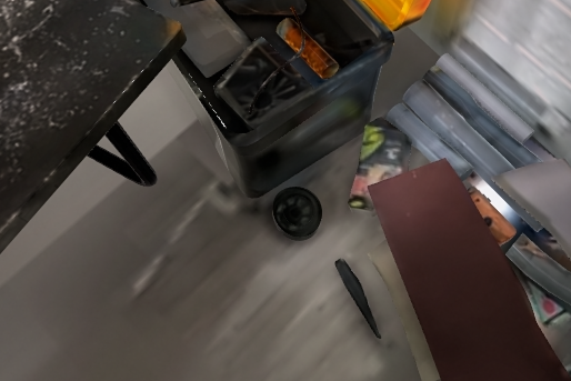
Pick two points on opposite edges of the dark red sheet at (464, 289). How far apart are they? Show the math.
Physical span: about 10.7 cm
Opposite edges: (416, 316), (510, 265)
Span in pixels = sqrt((510 - 416)^2 + (316 - 265)^2) = 107 px
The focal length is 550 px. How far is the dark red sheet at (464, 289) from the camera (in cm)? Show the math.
Depth = focal length * physical span / span in pixels = 550 * 10.7 / 107 = 55.0 cm
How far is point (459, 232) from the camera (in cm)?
56.2
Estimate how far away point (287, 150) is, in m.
0.536
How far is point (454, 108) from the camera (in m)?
0.636
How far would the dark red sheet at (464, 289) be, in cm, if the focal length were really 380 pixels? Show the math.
Depth = focal length * physical span / span in pixels = 380 * 10.7 / 107 = 38.0 cm
